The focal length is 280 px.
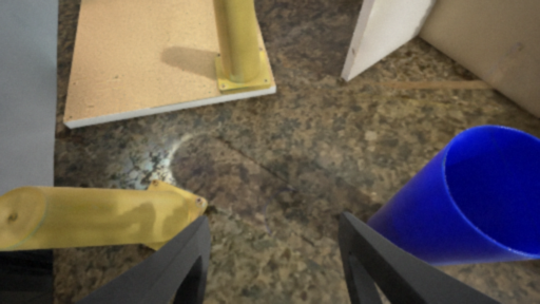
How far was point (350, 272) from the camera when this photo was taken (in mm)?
98

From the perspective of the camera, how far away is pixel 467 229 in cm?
12.5

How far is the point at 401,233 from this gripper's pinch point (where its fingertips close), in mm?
114

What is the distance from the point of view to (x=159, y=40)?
37.8cm

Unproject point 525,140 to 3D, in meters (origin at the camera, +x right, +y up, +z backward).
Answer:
(0.131, 0.006, -0.144)

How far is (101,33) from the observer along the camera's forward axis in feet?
1.266

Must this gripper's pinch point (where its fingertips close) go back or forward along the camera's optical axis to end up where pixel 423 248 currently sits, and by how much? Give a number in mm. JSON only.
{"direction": "forward", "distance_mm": 58}

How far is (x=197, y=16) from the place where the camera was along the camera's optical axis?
399 mm

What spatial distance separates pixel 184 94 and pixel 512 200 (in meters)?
0.314

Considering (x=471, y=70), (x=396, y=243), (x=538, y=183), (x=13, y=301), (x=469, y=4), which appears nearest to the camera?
(x=538, y=183)

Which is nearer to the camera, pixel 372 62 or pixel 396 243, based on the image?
pixel 396 243

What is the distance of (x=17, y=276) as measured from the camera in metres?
0.575

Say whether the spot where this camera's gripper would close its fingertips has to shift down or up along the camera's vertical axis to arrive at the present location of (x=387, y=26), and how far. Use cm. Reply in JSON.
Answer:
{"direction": "up", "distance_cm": 17.0}

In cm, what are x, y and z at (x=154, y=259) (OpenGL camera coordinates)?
(-3.0, -2.8, -7.4)

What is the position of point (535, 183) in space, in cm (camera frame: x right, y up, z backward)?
(14.2, -1.7, -15.1)

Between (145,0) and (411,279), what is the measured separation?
48.6 cm

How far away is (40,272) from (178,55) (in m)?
0.611

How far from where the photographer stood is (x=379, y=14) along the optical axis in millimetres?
283

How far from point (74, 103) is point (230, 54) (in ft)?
0.669

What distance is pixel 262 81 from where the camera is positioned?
333 millimetres

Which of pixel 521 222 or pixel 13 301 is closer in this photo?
pixel 521 222

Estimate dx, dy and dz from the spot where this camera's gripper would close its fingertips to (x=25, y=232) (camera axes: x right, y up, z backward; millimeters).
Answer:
(-112, -7, -15)

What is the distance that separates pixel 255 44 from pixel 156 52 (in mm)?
164

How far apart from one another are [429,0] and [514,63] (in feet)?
0.392

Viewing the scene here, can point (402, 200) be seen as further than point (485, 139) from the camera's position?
Yes

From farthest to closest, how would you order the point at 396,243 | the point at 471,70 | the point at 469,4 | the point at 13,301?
the point at 13,301 → the point at 471,70 → the point at 469,4 → the point at 396,243

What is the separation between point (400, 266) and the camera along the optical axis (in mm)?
67
